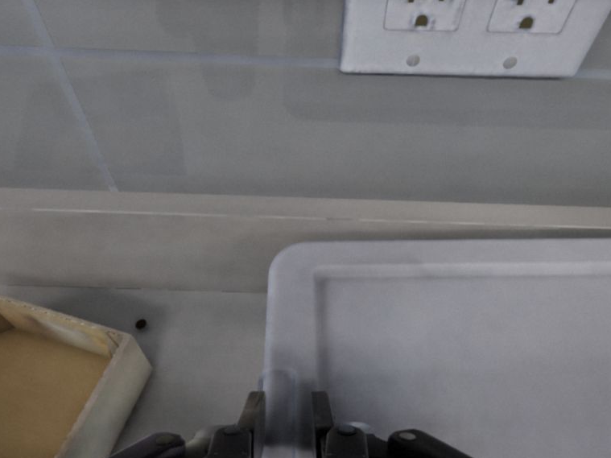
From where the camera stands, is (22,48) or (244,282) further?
(244,282)

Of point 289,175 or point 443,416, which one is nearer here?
point 443,416

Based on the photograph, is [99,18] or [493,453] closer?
[493,453]

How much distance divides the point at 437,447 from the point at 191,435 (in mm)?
234

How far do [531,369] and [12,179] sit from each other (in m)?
0.321

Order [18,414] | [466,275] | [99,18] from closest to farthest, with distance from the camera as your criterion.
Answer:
[99,18]
[466,275]
[18,414]

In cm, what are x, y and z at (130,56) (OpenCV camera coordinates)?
(-8.6, -8.5, 22.3)

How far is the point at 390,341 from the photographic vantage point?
0.693 feet

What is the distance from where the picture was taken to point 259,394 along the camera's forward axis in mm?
175

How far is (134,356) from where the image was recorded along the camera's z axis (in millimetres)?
300

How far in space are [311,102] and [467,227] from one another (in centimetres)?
13.5

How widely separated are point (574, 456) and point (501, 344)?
0.166ft

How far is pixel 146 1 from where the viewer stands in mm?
202

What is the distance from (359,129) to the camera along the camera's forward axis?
257 millimetres

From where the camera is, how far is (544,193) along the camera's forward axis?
298mm

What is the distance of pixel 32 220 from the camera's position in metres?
0.302

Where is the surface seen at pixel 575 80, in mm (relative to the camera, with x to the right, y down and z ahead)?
(137, -75, 230)

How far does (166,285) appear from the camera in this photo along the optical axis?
374 mm

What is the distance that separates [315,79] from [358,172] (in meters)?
0.073

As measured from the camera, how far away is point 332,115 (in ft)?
0.820

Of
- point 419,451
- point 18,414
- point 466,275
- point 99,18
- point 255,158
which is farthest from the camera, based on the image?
point 18,414

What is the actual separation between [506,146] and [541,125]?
21 millimetres

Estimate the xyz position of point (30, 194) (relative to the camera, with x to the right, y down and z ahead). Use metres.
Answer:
(-0.182, -0.023, 0.299)
